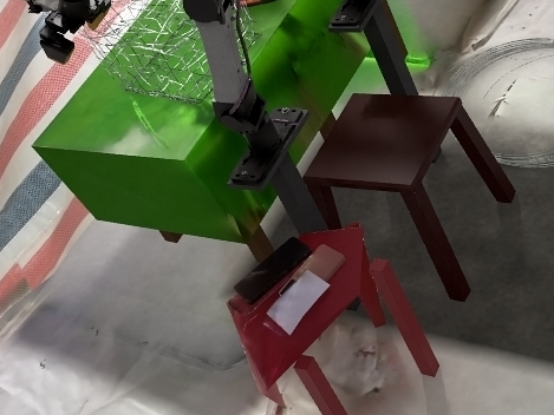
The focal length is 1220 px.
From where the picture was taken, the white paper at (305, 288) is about seven feet away.
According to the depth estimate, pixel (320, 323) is seven feet from the camera.
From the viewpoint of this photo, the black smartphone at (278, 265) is eight feet away.
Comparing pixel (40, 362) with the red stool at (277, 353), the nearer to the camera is the red stool at (277, 353).
